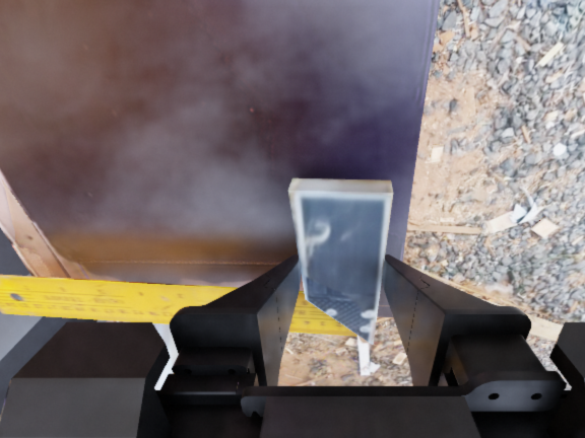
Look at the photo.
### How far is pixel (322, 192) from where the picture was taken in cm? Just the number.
13.4

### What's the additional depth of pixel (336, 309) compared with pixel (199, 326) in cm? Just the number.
7.4

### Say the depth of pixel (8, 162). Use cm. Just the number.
19.5

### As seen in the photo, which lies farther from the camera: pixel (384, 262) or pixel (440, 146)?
pixel (440, 146)

